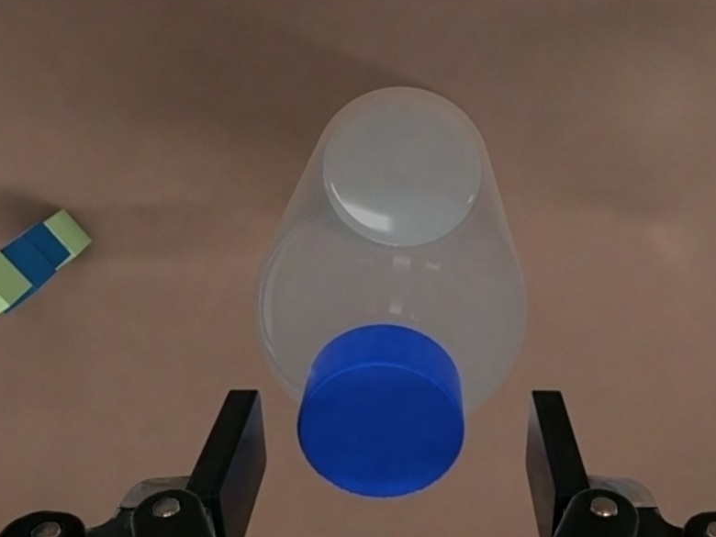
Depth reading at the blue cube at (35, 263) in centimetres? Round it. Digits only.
34
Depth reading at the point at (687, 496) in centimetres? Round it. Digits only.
42
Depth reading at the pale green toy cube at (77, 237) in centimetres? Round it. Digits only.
38
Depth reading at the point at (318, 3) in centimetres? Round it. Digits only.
33
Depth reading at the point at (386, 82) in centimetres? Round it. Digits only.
35
